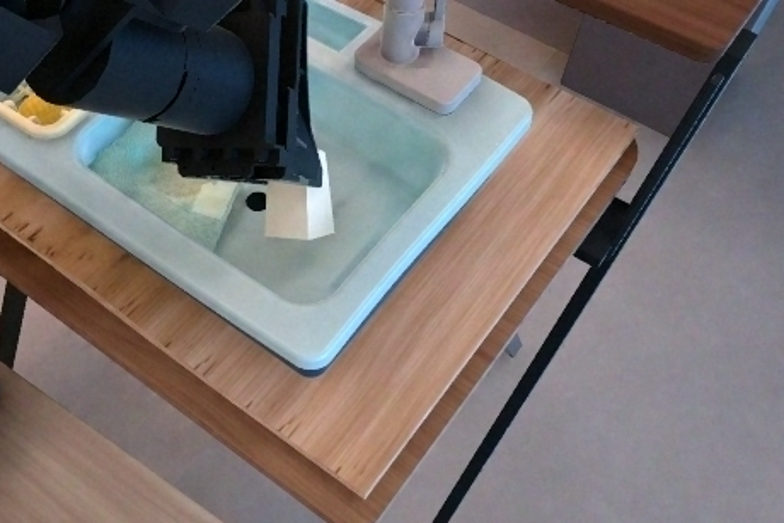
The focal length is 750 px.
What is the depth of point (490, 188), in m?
0.599
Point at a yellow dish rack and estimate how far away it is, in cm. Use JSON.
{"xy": [34, 125], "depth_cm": 51.2}
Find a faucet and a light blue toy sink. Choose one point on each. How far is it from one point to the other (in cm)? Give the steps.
Faucet: at (428, 29), depth ≈ 51.7 cm
Light blue toy sink: at (411, 140), depth ≈ 53.5 cm
Offset in the image plane ≈ 7.3 cm
Depth offset = 53.5 - 51.7 = 1.8 cm
Total distance = √(offset in the image plane² + depth offset²) = √(7.3² + 1.8²) = 7.5 cm
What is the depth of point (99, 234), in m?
0.578
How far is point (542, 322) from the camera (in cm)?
133.5
